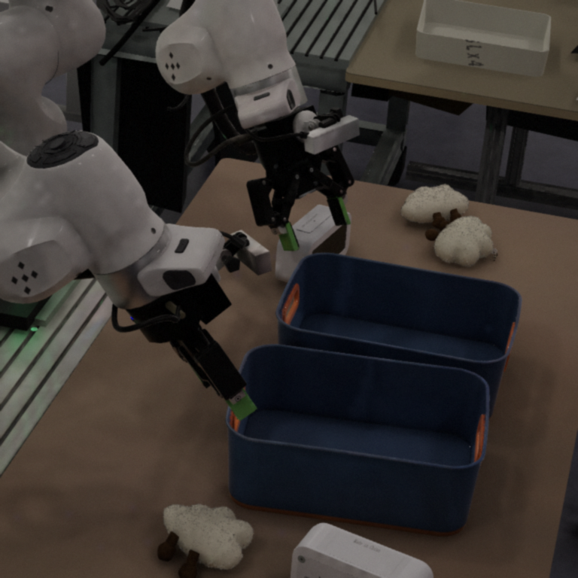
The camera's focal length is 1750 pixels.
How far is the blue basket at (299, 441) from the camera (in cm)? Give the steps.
True size: about 28.6 cm
Edge pixels: (225, 420), (484, 457)
Apparent size = sqrt((484 - 225)^2 + (457 - 420)^2) = 262 px
Depth = focal length * true size / apparent size = 1750 * 28.6 / 262 = 191.0 cm
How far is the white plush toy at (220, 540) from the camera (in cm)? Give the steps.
True size: about 8.8 cm
Edge pixels: (165, 540), (251, 540)
Apparent size = 251 - 165 = 86 px
Depth = focal length * true size / apparent size = 1750 * 8.8 / 86 = 179.1 cm
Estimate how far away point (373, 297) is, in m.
2.218
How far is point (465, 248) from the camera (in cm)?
238.9
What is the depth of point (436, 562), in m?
1.831
